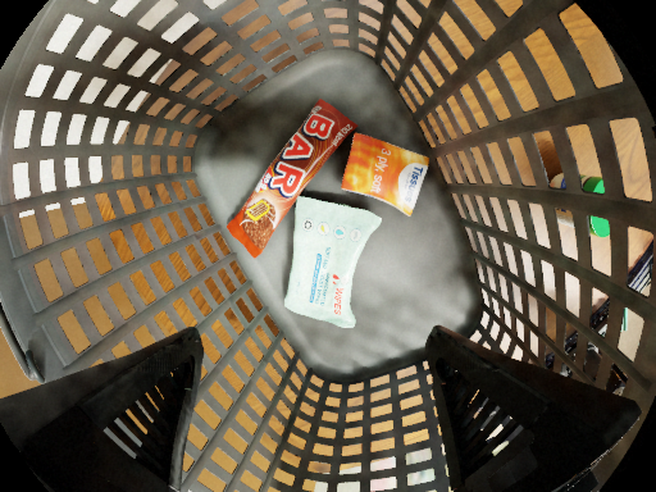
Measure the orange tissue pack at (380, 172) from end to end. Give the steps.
True size ≈ 6.8 cm
Endpoints: (348, 161), (420, 187)
Size in the image = √((420 − 348)² + (187 − 161)²) = 77 px
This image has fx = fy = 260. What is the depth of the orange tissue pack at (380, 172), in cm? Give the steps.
Distance = focal length × true size / size in the image = 260 × 6.8 / 77 = 23.0 cm
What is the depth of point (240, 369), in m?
0.210
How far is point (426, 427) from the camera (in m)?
0.194
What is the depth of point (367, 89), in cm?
22.1
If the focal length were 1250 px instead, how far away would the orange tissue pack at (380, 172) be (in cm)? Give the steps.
Distance = focal length × true size / size in the image = 1250 × 6.8 / 77 = 110.4 cm
